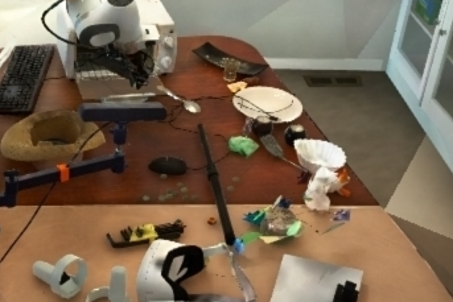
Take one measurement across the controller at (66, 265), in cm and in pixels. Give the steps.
Physical size ≈ 8.4 cm
Endpoints: (49, 284), (76, 255)
Size in the image = √((76 - 49)² + (284 - 255)²) = 40 px
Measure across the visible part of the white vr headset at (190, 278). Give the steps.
Physical size ≈ 25.6 cm
Endpoints: (137, 276), (250, 282)
Size in the image = √((250 - 137)² + (282 - 276)²) = 113 px
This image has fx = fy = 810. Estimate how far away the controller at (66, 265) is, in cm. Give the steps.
Depth = focal length × physical size / size in the image = 810 × 8.4 / 40 = 170.1 cm
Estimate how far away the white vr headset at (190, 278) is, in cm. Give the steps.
Depth = focal length × physical size / size in the image = 810 × 25.6 / 113 = 183.5 cm
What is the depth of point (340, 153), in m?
2.31
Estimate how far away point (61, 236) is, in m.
1.99
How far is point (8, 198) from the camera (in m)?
1.53
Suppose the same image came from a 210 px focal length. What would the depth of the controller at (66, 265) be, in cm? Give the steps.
Depth = focal length × physical size / size in the image = 210 × 8.4 / 40 = 44.1 cm
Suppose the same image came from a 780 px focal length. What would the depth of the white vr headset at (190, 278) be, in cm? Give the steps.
Depth = focal length × physical size / size in the image = 780 × 25.6 / 113 = 176.7 cm
